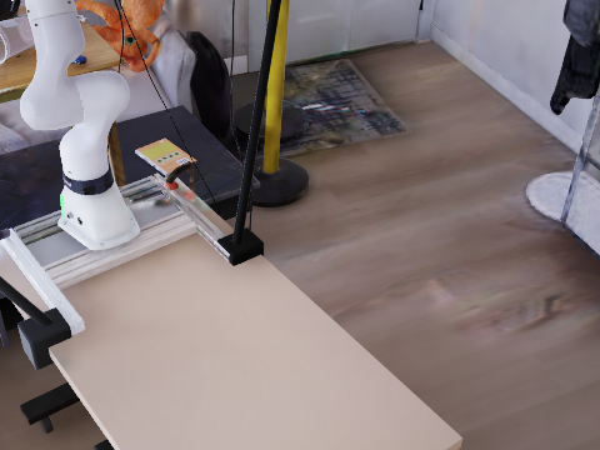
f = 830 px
Checking the point at (49, 426) against the point at (569, 16), the one with less depth is the point at (49, 426).
The Euclidean distance from the point at (393, 303) to the point at (569, 16) measures 1.2 metres.
Relative to the camera, the point at (370, 214) is deeper than the point at (91, 185) by 1.4 metres.
